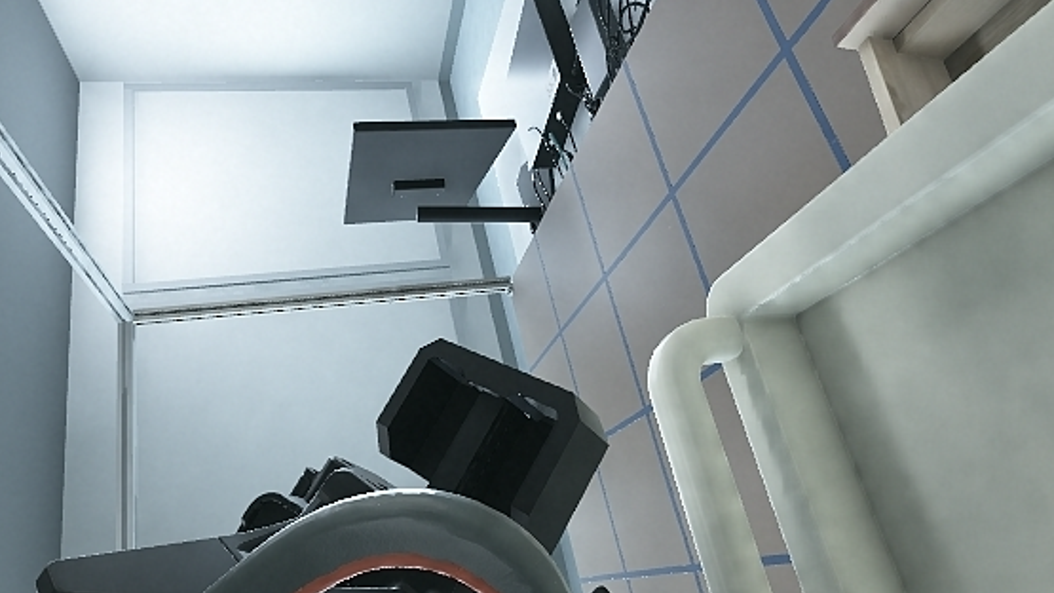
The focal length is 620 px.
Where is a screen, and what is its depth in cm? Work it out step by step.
Position in the image: (390, 183)
Endpoints: (347, 167), (554, 176)
Size in pixels = sqrt((554 - 347)^2 + (176 - 167)^2) = 207 px
Real size: about 46.9 cm
Distance from the camera = focal length * real size / size in pixels = 620 * 46.9 / 207 = 140.5 cm
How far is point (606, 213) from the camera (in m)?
1.03
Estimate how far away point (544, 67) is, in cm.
126.1
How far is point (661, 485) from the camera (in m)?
0.96
